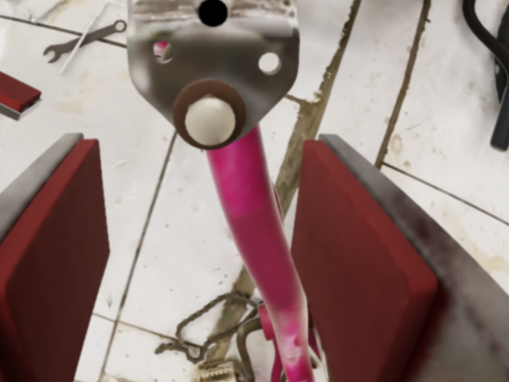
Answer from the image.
how far is the silver metal bracket in front of gripper along the direction its pointing
Tell me briefly.
=> 6.5 centimeters in the pointing direction.
Under 4.1 centimeters from my fingertips to the surface at [176, 121]?
=> nope
To center the silver metal bracket on the gripper's axis, what sideways and vertical motion is required? Tell me briefly.
=> Roughly 0.3 centimeters to the right and 2.9 centimeters up.
